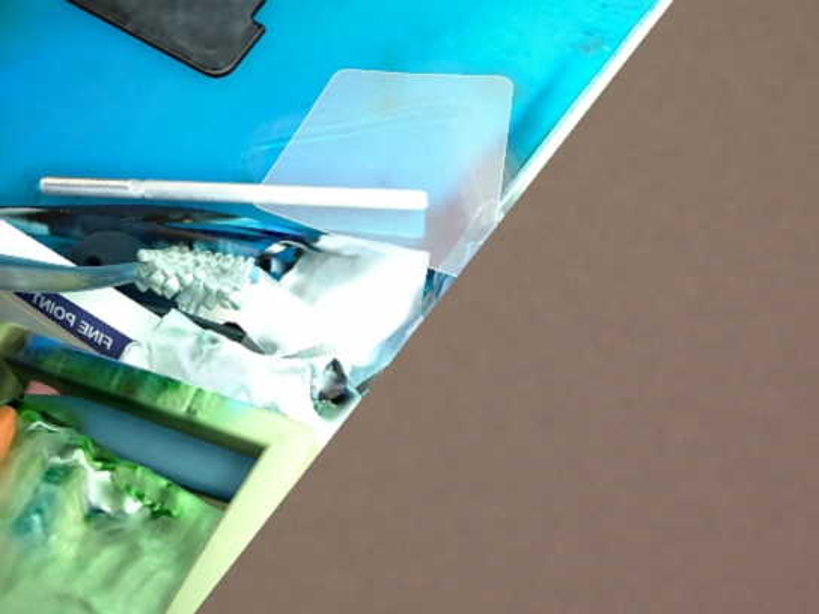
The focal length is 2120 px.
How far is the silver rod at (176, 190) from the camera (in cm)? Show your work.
Real size ≈ 6.3 cm
Edge pixels: (40, 185), (254, 193)
Size in pixels = √((254 - 40)² + (193 - 185)²) = 214 px
Depth = focal length · real size / size in pixels = 2120 · 6.3 / 214 = 62.4 cm
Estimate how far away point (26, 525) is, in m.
0.52
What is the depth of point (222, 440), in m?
0.54
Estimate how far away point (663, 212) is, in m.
0.30
